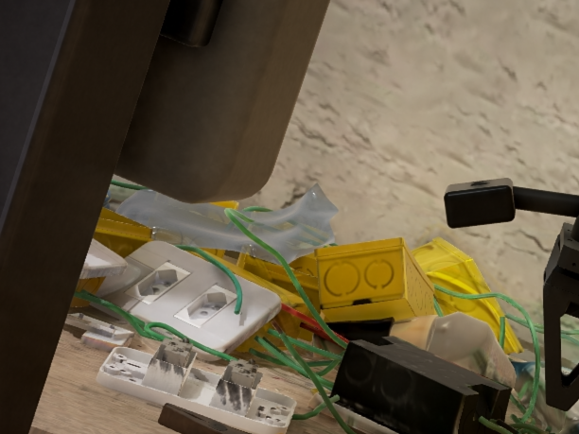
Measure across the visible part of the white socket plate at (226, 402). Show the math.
Actual span ~ 12.4 cm
Opposite edges: (113, 348), (295, 408)
Span in pixels = sqrt((295 - 113)**2 + (408 - 348)**2) = 192 px
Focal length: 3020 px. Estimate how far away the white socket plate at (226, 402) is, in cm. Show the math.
Distance = focal length * actual span / span in pixels = 3020 * 12.4 / 192 = 195.0 cm
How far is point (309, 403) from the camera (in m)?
2.020
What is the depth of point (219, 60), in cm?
149.0
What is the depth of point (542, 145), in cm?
242.7
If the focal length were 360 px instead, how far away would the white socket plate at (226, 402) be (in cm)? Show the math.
Distance = focal length * actual span / span in pixels = 360 * 12.4 / 192 = 23.2 cm
